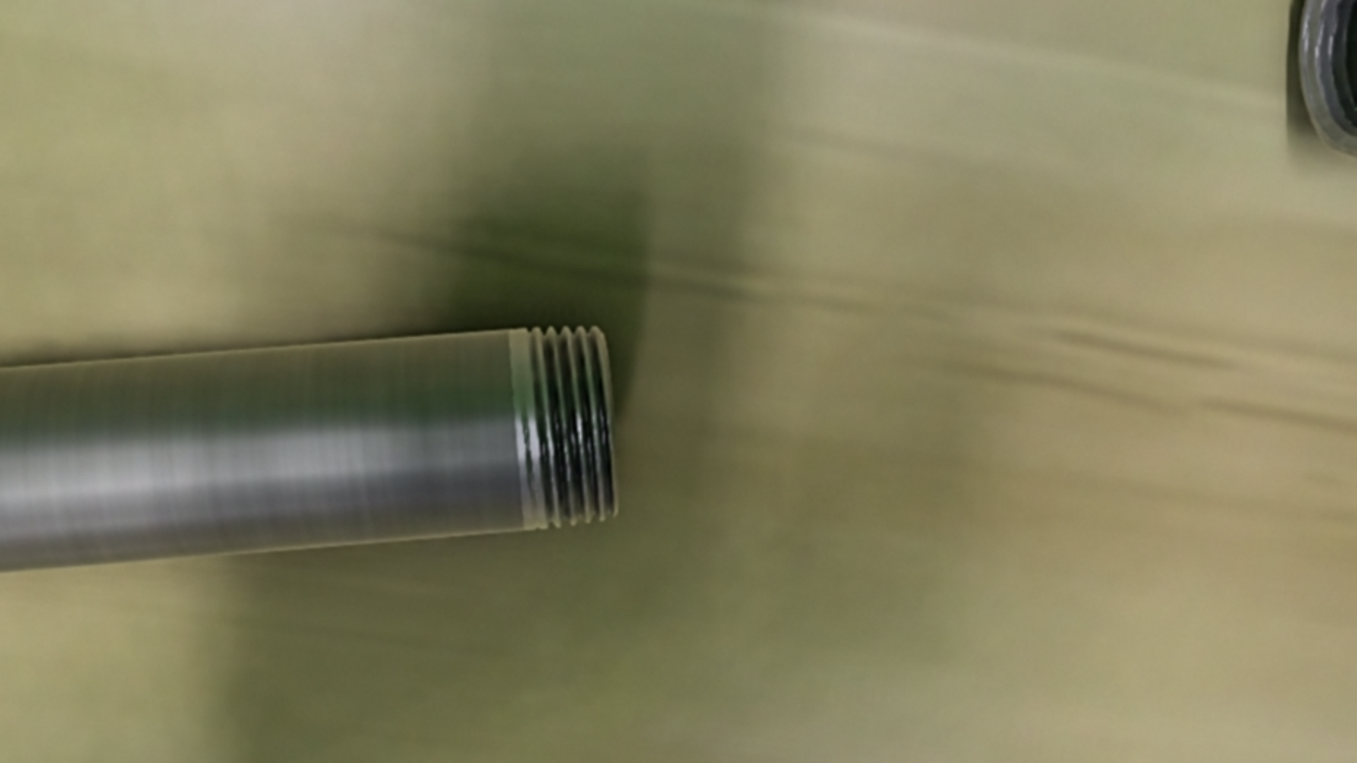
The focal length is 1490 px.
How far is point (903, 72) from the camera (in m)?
0.25
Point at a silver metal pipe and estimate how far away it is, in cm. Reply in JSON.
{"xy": [166, 469], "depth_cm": 21.9}
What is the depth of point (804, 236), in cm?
25.1
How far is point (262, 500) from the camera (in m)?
0.22
